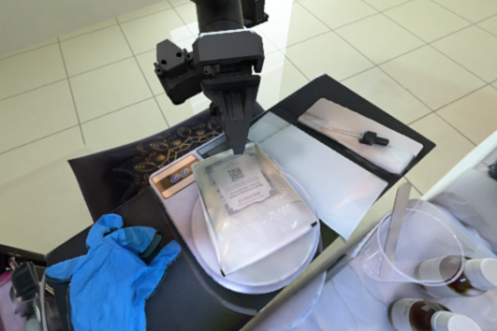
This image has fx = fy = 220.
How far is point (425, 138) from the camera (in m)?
0.35
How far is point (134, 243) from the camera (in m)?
0.28
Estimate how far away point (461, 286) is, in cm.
22.5
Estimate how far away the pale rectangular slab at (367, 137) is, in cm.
32.9
